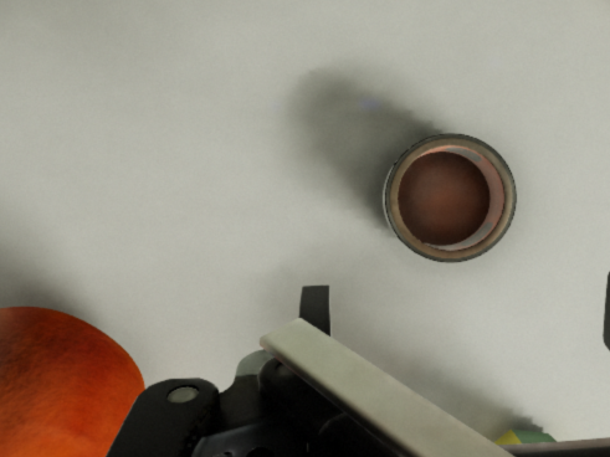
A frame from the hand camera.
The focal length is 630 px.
gripper cam: up or down to line up with the spot at (543, 153)?
A) down
B) up
B
gripper cam: up or down to line up with the spot at (177, 58)?
A) up
B) down
A
gripper cam: up or down to line up with the spot at (580, 352)?
A) up
B) down
B
Distance the end effector must still advance to draw even with the spot at (580, 352)?
A) 88 mm
B) 62 mm
C) 31 mm
D) 43 mm
B
